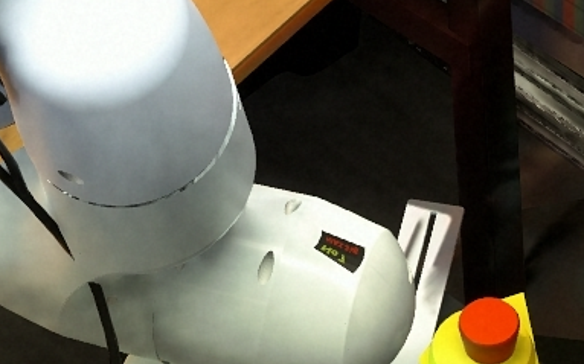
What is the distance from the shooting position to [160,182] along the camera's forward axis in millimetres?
1563

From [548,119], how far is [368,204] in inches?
7.90

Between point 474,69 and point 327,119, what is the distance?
639 mm

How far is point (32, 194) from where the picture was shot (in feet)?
5.64

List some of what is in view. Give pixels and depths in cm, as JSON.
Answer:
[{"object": "emergency stop button", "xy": [473, 361], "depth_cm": 210.8}]

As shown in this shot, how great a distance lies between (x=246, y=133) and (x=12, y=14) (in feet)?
0.56

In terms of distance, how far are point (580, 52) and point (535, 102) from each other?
3.85 inches

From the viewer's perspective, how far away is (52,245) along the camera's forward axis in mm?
1693

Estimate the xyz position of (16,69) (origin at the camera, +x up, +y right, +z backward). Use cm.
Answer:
(5.4, -13.2, -151.8)

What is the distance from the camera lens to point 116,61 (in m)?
1.50

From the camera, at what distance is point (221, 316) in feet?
5.63

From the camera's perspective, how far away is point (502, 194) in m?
2.80

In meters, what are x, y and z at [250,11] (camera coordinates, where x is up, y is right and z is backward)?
(0.120, -0.029, -2.240)

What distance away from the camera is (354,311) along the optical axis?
1.71 meters

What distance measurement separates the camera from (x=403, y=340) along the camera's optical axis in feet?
5.72
